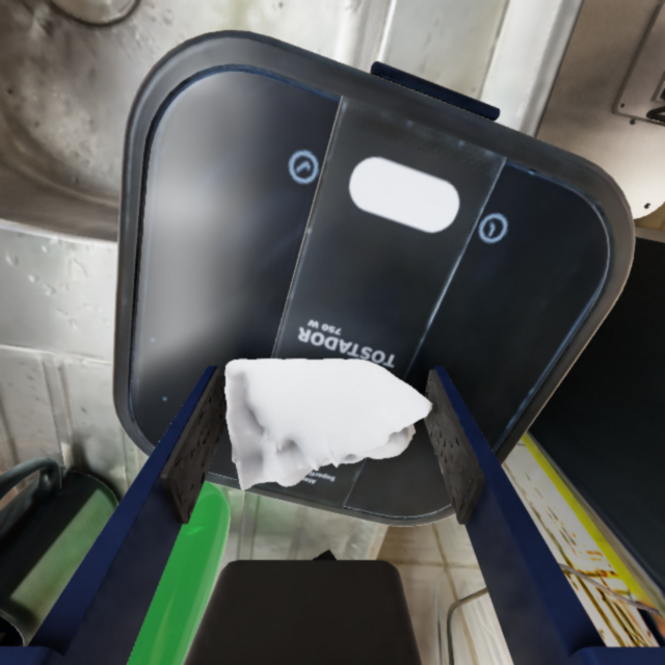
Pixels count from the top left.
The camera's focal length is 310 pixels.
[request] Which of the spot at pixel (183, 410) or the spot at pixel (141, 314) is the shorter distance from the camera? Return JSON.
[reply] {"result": "spot at pixel (183, 410)"}
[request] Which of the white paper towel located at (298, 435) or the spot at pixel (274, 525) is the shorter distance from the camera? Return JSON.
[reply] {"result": "white paper towel located at (298, 435)"}
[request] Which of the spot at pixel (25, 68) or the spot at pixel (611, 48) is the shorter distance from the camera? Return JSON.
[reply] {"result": "spot at pixel (25, 68)"}
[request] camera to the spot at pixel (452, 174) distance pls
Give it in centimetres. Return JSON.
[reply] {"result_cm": 11.3}
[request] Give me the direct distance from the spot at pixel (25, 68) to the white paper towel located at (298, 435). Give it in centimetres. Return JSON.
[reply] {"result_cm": 35.8}
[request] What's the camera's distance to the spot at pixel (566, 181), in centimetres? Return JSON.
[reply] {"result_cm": 11.4}
